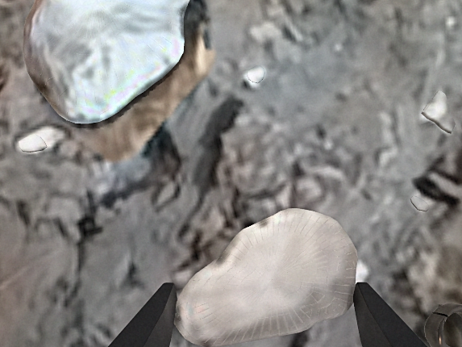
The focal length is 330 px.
1. How far does the small beige stone lie from the point of view of this shot?
A) 8.3cm
B) 13.2cm
C) 33.5cm
D) 21.0cm
B
2. width of the small beige stone?
A) 4.4cm
B) 0.9cm
C) 1.5cm
D) 2.6cm
A
3. Figure out the length of the small beige stone.
A) 7.8cm
B) 4.5cm
C) 13.8cm
D) 2.5cm
A
4. What distance separates the big white rock from the camera?
A) 6.5cm
B) 3.7cm
C) 11.6cm
D) 20.8cm
D
